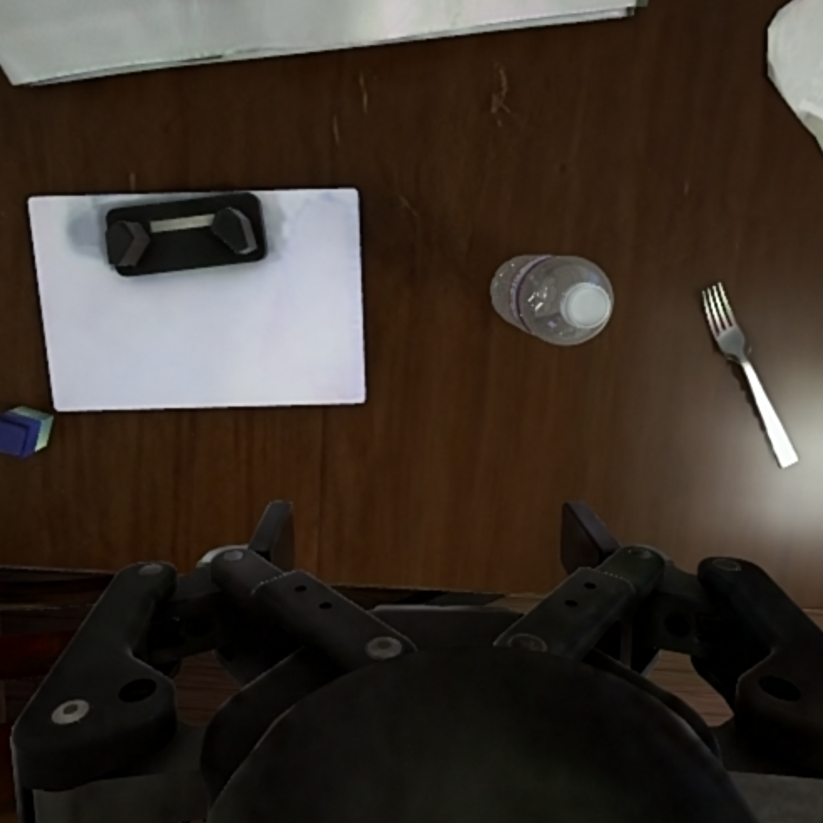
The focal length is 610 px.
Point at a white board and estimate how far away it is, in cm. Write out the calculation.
Pixel: (233, 325)
Endpoints: (40, 304), (361, 295)
Size in pixels = √((361 - 40)² + (304 - 295)²) = 321 px
Physical size ≈ 29.9 cm
Depth = focal length · physical size / size in pixels = 610 · 29.9 / 321 = 56.8 cm
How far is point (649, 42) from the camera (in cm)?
53.6
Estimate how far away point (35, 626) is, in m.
1.464
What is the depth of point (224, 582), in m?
0.141
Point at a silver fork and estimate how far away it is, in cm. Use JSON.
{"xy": [726, 340], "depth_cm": 57.8}
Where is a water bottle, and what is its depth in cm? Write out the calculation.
Pixel: (529, 291)
Endpoints: (552, 256), (552, 342)
Size in pixels = 342 - 256 = 86 px
Physical size ≈ 6.0 cm
Depth = focal length · physical size / size in pixels = 610 · 6.0 / 86 = 42.6 cm
